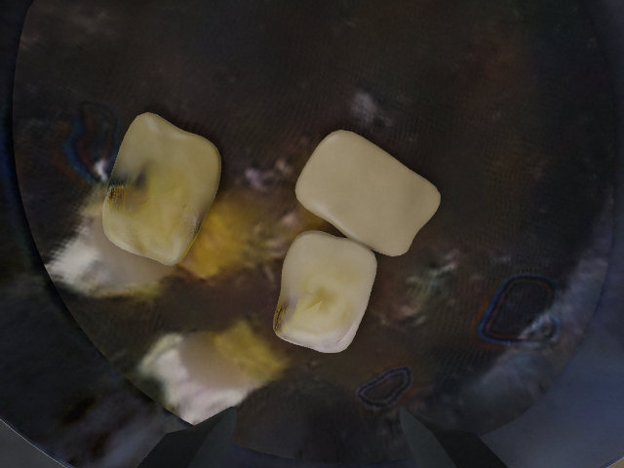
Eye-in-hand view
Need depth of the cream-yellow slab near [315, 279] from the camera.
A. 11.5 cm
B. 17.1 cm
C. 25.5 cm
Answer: B
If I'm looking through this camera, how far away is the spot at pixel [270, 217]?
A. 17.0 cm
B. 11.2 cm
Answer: A
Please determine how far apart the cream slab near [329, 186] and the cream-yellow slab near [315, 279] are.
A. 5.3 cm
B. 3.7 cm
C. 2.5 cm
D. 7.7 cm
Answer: A
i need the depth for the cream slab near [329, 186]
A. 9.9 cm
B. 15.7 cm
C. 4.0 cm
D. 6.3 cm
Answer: B
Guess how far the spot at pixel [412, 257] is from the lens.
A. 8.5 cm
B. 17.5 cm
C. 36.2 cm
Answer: B
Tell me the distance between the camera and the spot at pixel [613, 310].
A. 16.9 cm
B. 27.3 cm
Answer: A
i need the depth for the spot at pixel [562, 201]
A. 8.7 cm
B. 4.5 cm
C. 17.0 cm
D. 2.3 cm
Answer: C
